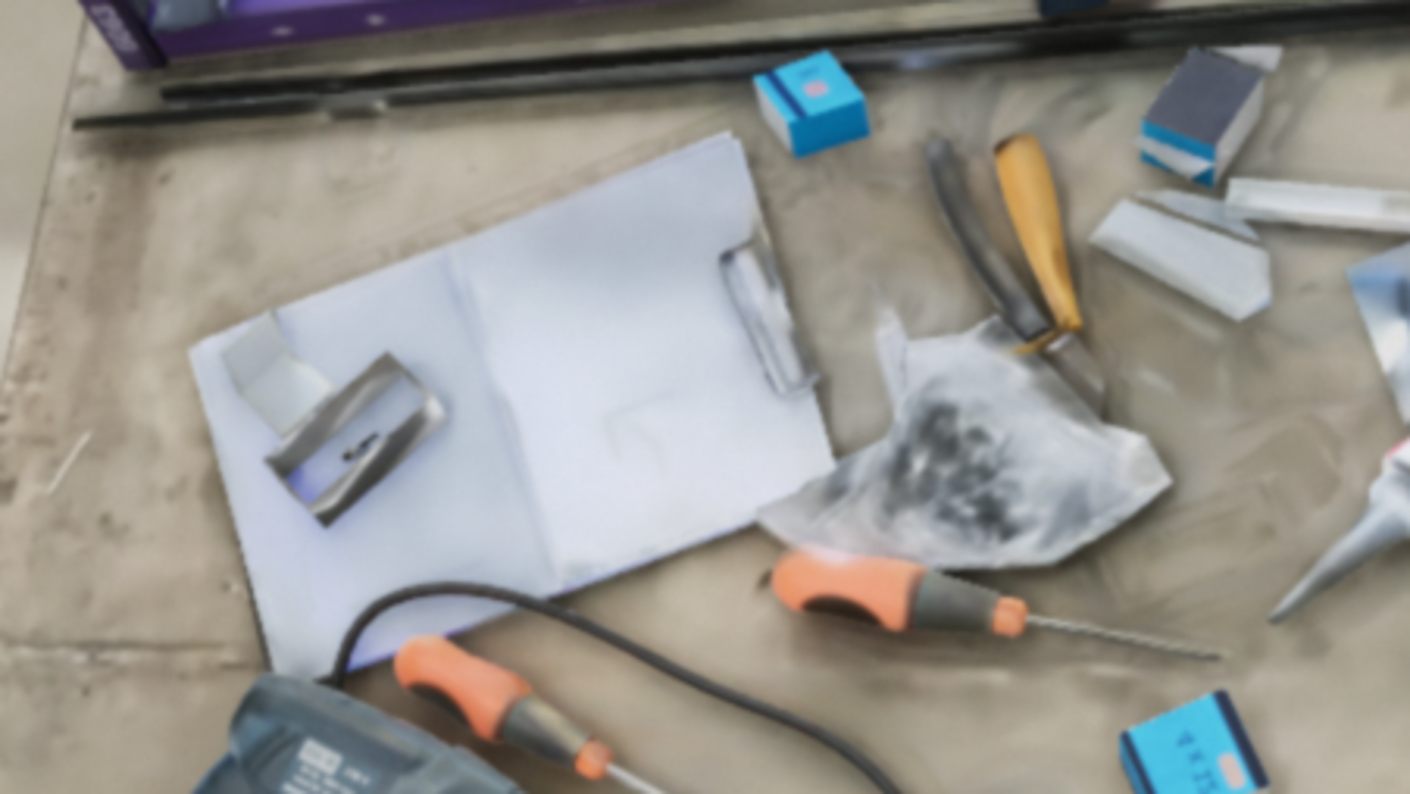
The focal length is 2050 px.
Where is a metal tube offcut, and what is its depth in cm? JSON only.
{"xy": [304, 448], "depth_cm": 104.9}
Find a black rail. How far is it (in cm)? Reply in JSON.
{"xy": [379, 92], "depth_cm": 114.5}
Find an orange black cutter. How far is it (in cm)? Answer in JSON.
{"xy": [1020, 173], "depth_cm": 104.4}
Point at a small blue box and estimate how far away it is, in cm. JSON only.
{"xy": [1208, 745], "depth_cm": 89.2}
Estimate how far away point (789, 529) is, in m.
0.991
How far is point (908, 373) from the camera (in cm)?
101.0
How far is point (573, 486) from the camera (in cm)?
102.2
